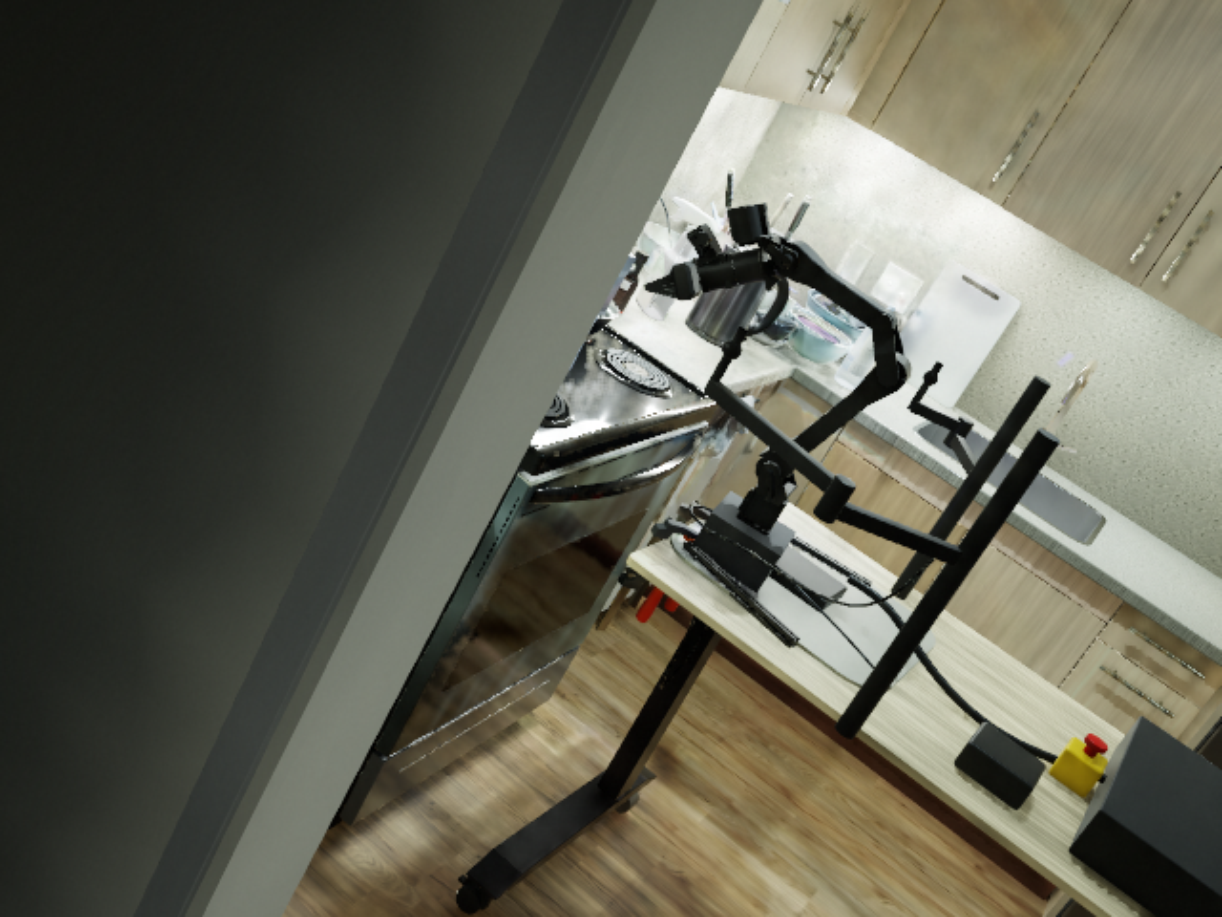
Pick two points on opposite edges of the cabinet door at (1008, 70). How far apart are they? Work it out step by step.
Actual size ~ 41.9 cm
Edge pixels: (929, 23), (1065, 104)
Size in pixels = sqrt((1065 - 929)**2 + (104 - 23)**2) = 158 px
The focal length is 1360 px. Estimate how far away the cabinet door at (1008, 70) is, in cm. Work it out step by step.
Distance = focal length * actual size / size in pixels = 1360 * 41.9 / 158 = 360.7 cm
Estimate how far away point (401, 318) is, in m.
1.017
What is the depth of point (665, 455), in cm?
274.4
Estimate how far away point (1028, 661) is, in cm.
347.1
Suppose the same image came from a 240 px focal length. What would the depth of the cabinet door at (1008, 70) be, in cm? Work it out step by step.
Distance = focal length * actual size / size in pixels = 240 * 41.9 / 158 = 63.6 cm
